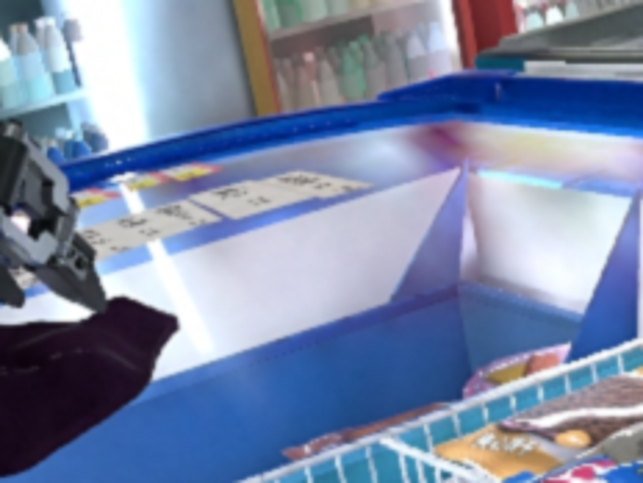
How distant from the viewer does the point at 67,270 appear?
22.02 inches

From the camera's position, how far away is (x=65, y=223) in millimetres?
539

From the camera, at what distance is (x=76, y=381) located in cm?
61.9

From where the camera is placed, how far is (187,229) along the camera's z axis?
3.043 feet

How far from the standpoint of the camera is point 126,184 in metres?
1.128

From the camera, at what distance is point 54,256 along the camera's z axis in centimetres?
53.5

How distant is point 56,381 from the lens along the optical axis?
61.6cm

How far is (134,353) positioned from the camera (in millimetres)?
669

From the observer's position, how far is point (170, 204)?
1.023 m
